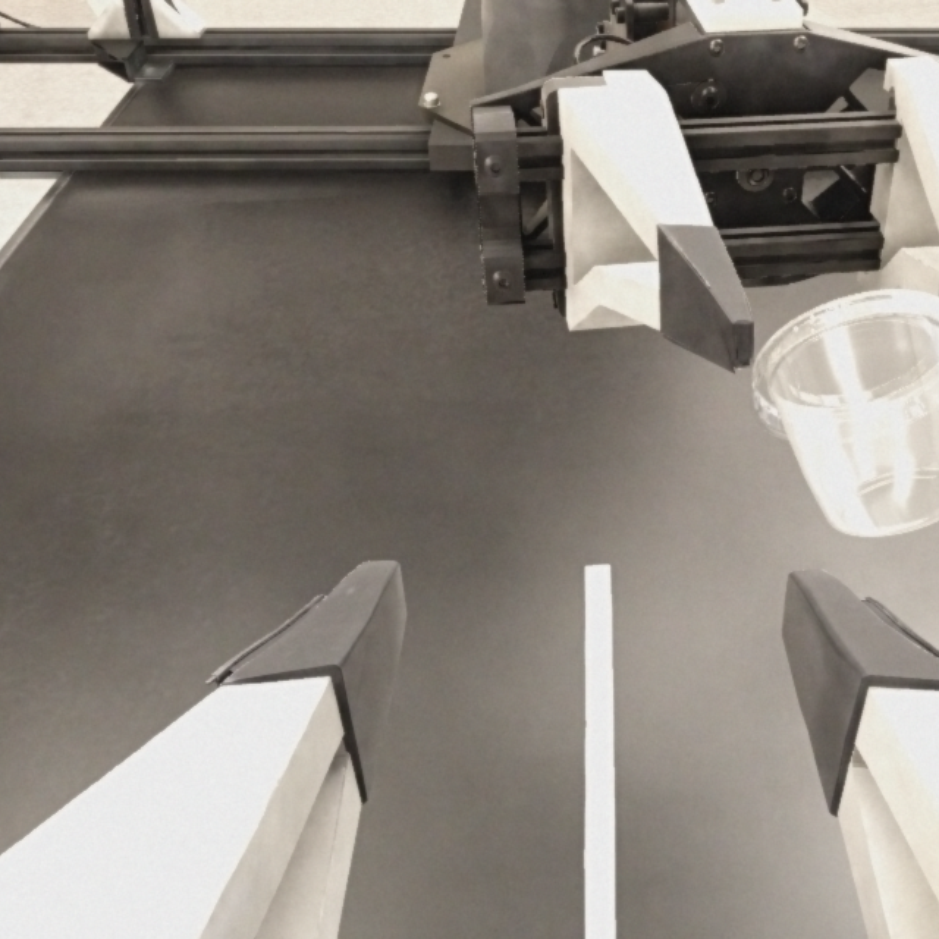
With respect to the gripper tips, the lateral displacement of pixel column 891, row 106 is 7.5 cm right.
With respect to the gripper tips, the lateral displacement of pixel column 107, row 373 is 23.0 cm left.
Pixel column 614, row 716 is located 23.7 cm from the end effector's fingertips.
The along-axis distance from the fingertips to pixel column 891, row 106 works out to 18.0 cm.
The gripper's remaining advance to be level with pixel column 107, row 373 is 33.0 cm.
